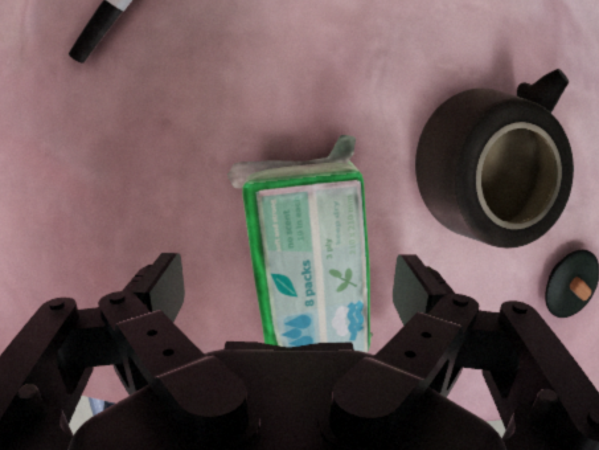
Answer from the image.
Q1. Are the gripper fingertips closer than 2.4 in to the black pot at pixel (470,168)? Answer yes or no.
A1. no

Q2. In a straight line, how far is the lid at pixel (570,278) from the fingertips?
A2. 0.240 m

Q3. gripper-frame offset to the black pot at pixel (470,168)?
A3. 0.095 m right; 0.038 m up; 0.043 m forward

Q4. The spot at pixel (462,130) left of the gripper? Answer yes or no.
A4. no

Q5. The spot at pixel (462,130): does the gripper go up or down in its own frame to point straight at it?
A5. up

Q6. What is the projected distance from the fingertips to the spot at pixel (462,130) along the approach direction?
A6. 0.049 m

